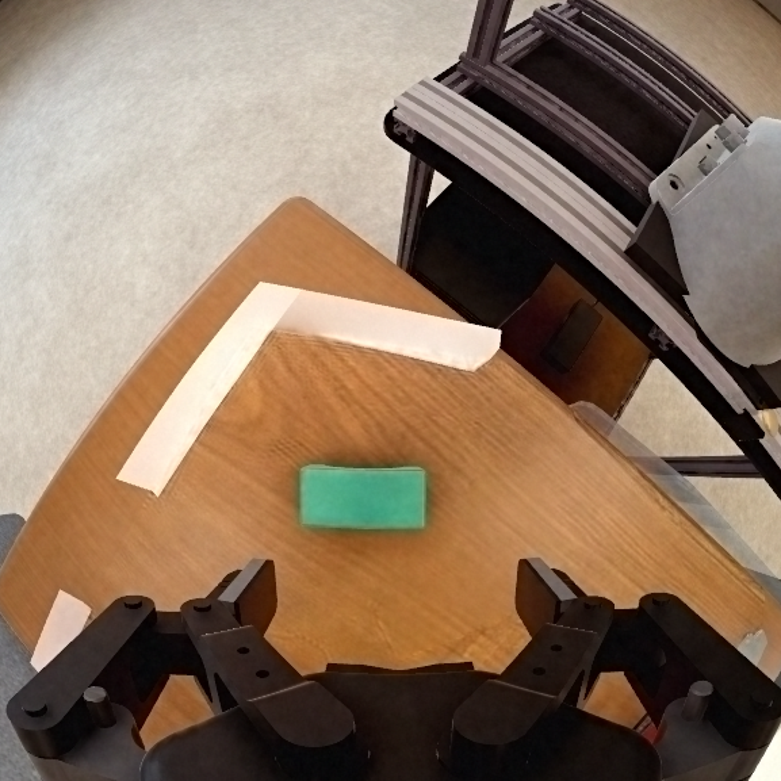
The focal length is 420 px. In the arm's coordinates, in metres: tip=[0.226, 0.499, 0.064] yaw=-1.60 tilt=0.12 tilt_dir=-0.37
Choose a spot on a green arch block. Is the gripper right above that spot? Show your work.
Green arch block: at (402, 504)
Spot straight below the gripper: (388, 535)
Offset right in the image ~ 0.005 m
Offset up in the image ~ 0.022 m
Image right, in the arm's axes = (cos(yaw), sin(yaw)) = (cos(-1.60), sin(-1.60)) = (-0.029, -1.000)
Image up, in the arm's axes = (-sin(yaw), cos(yaw)) = (1.000, -0.029)
Move = offset right * image right + offset up * image up = 0.005 * (-0.029, -1.000) + 0.022 * (1.000, -0.029) = (0.022, -0.006) m
Goal = tip + move = (0.226, 0.499) + (0.022, -0.006) = (0.248, 0.493) m
Distance to move = sqrt(0.022**2 + (-0.006)**2) = 0.023 m
Lined up (within 0.02 m)? 0.023 >= 0.02, so no
